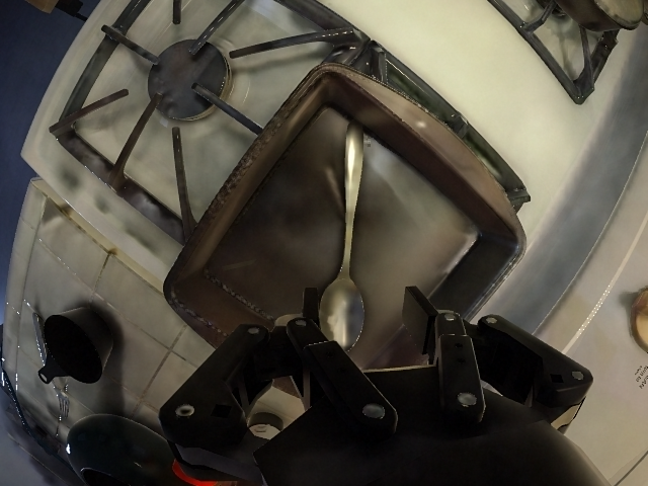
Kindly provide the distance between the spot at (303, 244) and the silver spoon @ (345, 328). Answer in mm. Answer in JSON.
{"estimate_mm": 83}

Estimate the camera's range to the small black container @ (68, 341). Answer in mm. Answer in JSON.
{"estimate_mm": 276}

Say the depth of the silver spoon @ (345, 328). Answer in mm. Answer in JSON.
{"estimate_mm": 266}

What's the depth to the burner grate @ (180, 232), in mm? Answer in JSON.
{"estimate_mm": 270}

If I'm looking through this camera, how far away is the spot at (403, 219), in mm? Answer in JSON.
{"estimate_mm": 257}

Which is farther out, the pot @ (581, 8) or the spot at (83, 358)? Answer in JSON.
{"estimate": "spot at (83, 358)"}

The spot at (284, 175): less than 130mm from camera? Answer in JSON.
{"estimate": false}

